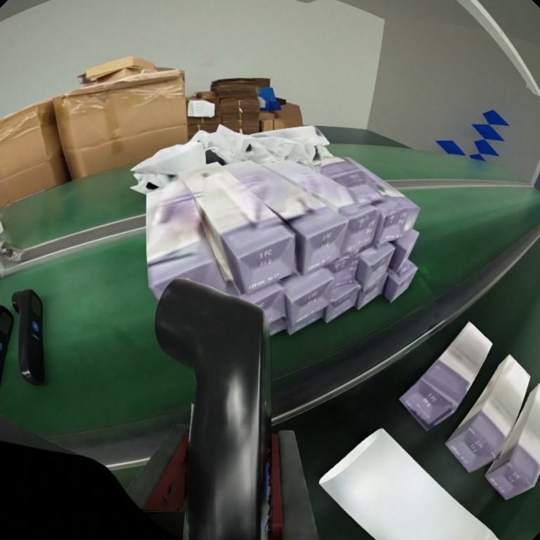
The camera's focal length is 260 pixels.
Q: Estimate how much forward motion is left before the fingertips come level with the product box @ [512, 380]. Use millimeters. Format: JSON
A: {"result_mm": 126}
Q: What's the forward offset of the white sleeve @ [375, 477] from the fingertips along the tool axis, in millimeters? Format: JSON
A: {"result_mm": 62}
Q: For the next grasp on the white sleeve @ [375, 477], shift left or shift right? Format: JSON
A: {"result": "right"}
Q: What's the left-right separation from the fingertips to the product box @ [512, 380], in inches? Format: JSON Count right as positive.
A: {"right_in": 12.1}
